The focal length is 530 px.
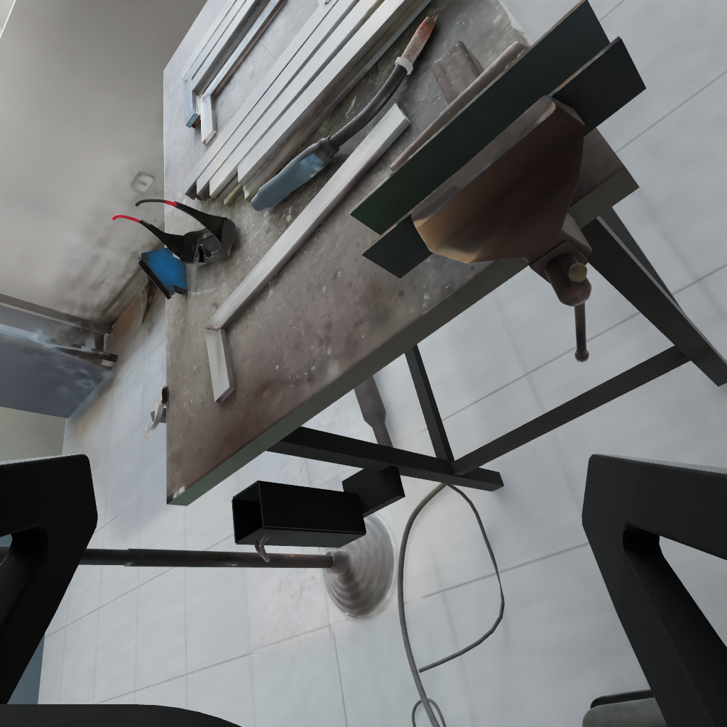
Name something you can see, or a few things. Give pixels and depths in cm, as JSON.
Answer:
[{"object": "grey round base stand", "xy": [366, 580], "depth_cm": 160.4}, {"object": "blue welding torch", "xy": [297, 177], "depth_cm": 73.5}]

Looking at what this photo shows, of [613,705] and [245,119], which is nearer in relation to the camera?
[245,119]

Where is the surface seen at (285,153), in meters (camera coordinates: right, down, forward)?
(-0.118, -0.320, 0.804)

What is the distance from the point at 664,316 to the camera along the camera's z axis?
825 millimetres

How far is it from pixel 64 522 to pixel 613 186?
1.532ft

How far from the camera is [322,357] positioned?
2.057ft

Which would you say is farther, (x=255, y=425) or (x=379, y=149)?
(x=255, y=425)

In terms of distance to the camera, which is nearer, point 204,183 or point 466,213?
point 466,213

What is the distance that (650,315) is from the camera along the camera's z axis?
0.813 metres

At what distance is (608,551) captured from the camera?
0.285ft

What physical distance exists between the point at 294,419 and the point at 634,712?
0.831 metres

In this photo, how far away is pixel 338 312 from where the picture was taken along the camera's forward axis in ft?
2.062

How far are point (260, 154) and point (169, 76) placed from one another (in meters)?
0.801

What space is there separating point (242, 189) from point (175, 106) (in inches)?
22.64

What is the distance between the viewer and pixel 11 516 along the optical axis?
0.074m

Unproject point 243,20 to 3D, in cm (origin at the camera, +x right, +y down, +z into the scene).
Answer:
(-23.4, -67.2, 103.4)

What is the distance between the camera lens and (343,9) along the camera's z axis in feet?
2.463

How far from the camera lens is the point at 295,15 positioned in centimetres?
93.5
